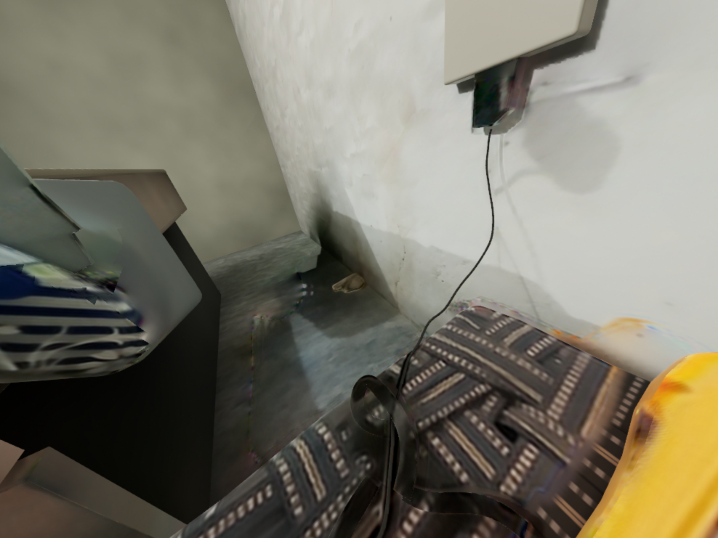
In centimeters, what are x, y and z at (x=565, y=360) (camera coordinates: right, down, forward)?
(21.1, 9.5, 21.8)

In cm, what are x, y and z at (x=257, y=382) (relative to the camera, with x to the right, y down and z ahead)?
(-35.6, 40.8, 76.1)

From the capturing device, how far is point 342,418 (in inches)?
8.14

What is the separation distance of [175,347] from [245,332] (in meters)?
0.37

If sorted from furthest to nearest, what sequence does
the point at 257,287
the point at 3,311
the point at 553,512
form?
1. the point at 257,287
2. the point at 3,311
3. the point at 553,512

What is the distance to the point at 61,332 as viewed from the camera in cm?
20.0

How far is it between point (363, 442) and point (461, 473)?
82 millimetres

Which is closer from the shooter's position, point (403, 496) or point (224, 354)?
point (403, 496)

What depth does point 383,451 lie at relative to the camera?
187 mm

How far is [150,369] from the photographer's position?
508mm

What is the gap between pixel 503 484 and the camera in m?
0.16

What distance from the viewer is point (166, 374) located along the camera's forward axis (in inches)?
21.77

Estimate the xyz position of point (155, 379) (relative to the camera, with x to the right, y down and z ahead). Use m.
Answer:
(-0.477, 0.265, 0.509)

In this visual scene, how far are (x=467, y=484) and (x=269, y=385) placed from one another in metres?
0.73

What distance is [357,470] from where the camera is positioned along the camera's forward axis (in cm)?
17.9

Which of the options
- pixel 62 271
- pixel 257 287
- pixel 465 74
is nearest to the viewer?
pixel 62 271

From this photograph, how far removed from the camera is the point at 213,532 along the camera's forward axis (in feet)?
0.51

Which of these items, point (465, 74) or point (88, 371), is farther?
point (465, 74)

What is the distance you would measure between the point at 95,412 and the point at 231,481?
1.190 feet

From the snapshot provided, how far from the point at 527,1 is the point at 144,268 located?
591mm

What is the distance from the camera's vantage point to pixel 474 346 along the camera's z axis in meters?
0.25

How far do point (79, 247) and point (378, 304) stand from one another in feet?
2.94

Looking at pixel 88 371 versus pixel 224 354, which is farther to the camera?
pixel 224 354
